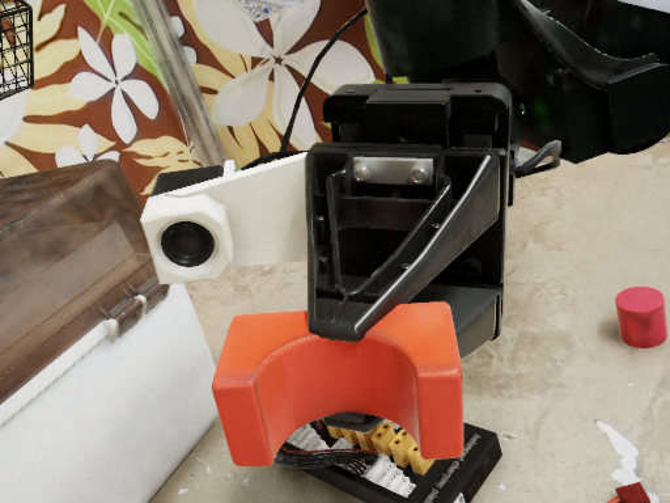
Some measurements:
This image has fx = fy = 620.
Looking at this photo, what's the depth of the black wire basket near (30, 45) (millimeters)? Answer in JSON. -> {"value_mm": 487}
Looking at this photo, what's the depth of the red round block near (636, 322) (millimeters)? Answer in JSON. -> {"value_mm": 405}
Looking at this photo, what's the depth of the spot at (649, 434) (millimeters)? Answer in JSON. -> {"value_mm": 354}
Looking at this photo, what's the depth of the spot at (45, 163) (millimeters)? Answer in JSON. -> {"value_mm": 684}
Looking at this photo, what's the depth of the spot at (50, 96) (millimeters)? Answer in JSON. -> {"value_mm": 700}
